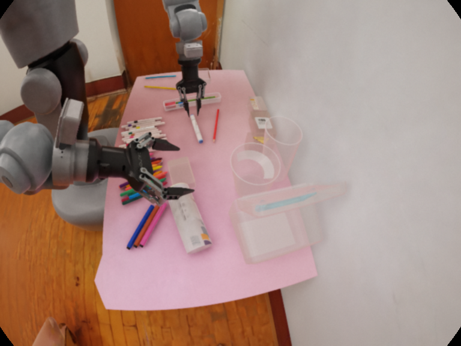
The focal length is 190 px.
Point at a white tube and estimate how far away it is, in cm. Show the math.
Location: (185, 216)
Endpoints: (177, 228), (201, 218)
Size in the image = √((201 − 177)² + (228 − 218)²) = 26 px
Real size ≈ 5.9 cm
Distance from the camera = focal length × real size / size in the image = 190 × 5.9 / 26 = 43.1 cm
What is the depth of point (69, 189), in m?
0.678
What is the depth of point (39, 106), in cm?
31.4
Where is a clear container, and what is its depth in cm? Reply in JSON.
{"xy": [245, 162], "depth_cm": 51.1}
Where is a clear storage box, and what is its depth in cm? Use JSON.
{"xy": [263, 214], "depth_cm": 26.0}
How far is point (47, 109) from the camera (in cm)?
33.2
